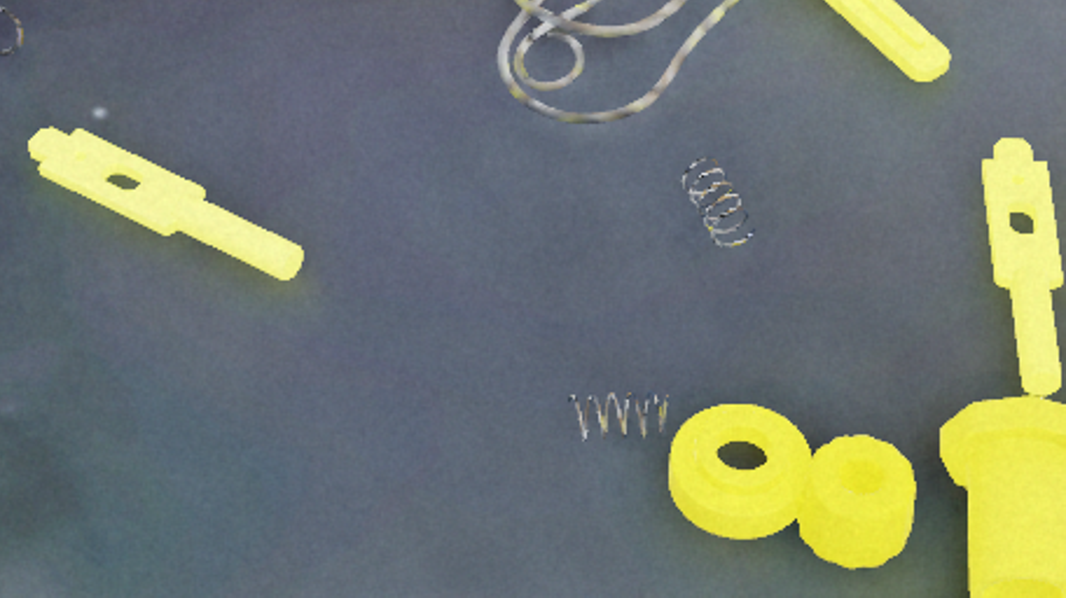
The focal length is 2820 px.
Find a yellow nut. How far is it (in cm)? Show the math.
Pixel: (847, 501)
Edge pixels: (843, 565), (872, 437)
Size in pixels = √((872 − 843)² + (565 − 437)²) = 131 px
Real size ≈ 2.1 cm
Depth = focal length × real size / size in pixels = 2820 × 2.1 / 131 = 45.2 cm
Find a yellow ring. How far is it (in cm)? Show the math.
Pixel: (700, 484)
Edge pixels: (720, 534), (753, 406)
Size in pixels = √((753 − 720)² + (534 − 406)²) = 132 px
Real size ≈ 2.2 cm
Depth = focal length × real size / size in pixels = 2820 × 2.2 / 132 = 47.0 cm
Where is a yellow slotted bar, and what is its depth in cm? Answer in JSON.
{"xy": [176, 197], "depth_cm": 48.9}
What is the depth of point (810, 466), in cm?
44.0
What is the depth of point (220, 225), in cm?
48.2
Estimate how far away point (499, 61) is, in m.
0.514
